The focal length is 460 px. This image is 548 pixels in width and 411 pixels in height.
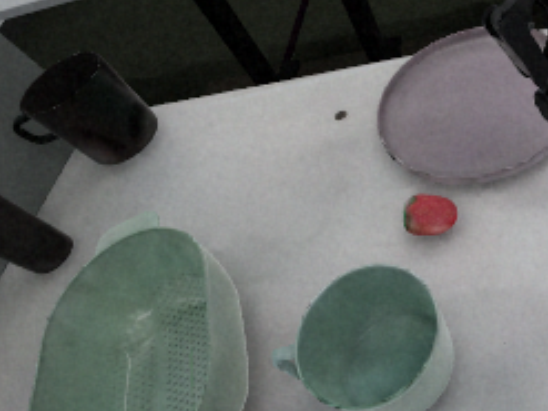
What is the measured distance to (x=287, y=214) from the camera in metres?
0.613

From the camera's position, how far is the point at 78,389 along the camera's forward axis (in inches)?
21.17

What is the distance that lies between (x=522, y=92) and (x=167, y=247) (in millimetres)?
457

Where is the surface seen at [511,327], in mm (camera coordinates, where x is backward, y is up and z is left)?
(-373, -113, -218)

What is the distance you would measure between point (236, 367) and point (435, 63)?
47.4 cm

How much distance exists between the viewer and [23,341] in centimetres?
72.5

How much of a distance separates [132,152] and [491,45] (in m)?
0.572

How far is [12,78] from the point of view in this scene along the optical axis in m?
0.902

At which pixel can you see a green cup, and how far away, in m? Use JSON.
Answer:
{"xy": [391, 369], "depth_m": 0.415}

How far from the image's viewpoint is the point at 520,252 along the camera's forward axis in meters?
0.408

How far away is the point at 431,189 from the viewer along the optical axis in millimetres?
513

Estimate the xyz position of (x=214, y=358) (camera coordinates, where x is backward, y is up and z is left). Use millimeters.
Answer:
(-422, -130, 39)

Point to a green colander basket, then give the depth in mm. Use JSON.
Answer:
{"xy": [169, 378], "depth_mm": 555}

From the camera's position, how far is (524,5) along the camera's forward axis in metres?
0.240

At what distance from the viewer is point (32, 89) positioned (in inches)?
33.50
